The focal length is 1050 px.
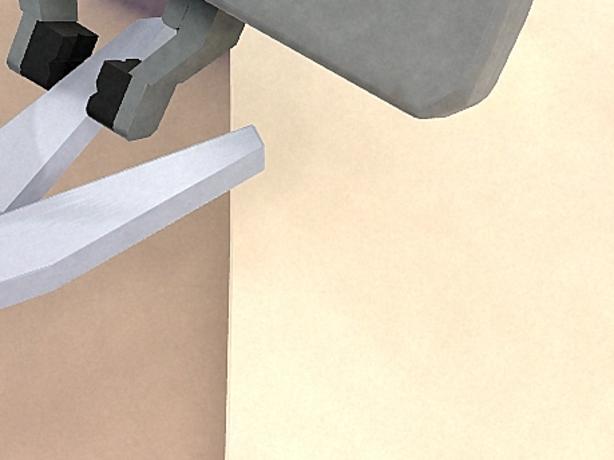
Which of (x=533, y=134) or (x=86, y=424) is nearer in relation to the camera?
(x=86, y=424)

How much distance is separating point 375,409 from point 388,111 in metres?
0.10

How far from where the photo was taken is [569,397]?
30.8cm

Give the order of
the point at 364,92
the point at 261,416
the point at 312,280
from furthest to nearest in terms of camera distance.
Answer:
1. the point at 364,92
2. the point at 312,280
3. the point at 261,416

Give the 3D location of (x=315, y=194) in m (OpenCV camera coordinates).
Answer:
(0.003, -0.011, 0.325)

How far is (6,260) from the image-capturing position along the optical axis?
267 millimetres

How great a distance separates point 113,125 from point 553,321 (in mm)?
143

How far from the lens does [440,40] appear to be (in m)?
0.24

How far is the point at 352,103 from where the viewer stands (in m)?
0.34

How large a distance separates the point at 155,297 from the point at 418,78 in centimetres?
12.4

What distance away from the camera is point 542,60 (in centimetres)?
36.4

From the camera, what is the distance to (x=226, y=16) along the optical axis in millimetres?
272

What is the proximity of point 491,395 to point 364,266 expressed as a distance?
0.05 meters

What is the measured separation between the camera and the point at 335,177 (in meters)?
0.33

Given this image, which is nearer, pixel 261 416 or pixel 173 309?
pixel 261 416

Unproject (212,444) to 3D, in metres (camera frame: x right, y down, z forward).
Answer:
(-0.028, 0.063, 0.308)

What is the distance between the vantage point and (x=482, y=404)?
30.3 cm

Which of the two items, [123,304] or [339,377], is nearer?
[339,377]

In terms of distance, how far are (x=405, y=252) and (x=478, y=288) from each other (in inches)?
0.97

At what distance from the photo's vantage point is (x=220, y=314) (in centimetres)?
32.6

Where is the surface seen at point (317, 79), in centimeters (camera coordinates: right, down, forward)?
(0.4, -5.0, 34.6)

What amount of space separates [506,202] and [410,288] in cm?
4.6

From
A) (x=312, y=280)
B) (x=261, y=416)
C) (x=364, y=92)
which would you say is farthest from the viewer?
(x=364, y=92)
